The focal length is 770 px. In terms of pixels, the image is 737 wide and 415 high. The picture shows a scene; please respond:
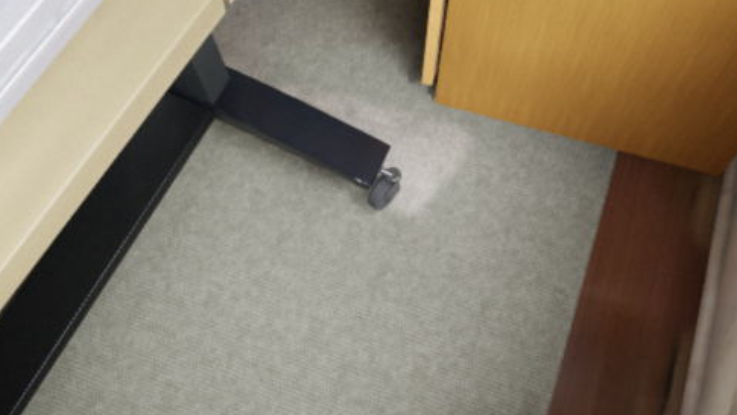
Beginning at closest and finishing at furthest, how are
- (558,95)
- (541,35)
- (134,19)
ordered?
(134,19)
(541,35)
(558,95)

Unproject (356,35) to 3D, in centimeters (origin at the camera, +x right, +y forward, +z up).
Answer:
(-2.1, 131.9, 28.9)

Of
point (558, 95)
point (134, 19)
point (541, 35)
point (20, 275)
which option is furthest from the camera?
point (558, 95)

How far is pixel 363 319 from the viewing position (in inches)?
43.82

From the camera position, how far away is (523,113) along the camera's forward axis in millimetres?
1216

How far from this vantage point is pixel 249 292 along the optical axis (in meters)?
1.130

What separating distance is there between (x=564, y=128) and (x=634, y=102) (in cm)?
12.9

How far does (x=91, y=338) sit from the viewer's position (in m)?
1.101

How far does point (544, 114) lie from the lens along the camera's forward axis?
1.203 metres

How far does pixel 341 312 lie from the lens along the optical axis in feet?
3.667

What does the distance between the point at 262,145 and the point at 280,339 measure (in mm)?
321

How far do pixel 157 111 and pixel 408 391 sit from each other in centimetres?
54.9

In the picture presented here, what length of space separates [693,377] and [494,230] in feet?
1.138

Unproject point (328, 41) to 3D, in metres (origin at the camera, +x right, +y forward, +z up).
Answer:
(-0.067, 1.314, 0.278)

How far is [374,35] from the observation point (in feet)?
4.327

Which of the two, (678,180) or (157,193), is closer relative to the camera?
(157,193)

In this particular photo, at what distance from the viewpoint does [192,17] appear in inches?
18.35

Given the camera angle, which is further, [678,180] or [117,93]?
[678,180]

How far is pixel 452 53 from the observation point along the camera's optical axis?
114.4 centimetres

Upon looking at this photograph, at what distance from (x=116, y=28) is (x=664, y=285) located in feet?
3.045

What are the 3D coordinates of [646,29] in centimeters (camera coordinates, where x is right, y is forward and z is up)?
(35.0, 98.8, 22.3)

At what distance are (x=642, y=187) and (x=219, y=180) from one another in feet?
2.163

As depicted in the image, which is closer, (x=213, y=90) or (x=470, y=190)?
(x=213, y=90)
